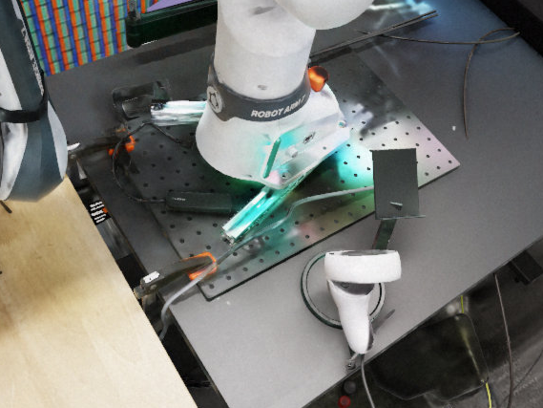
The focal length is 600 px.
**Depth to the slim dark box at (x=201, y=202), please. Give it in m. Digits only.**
0.817

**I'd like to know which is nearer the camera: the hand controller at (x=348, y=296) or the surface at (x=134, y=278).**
hand controller at (x=348, y=296)

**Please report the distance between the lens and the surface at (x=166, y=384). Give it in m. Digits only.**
0.709

